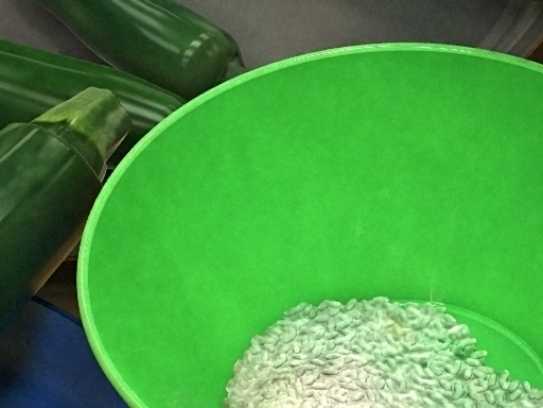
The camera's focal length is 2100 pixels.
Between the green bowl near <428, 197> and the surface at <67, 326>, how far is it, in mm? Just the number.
106
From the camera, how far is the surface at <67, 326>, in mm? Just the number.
573
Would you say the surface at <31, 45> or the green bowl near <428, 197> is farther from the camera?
surface at <31, 45>
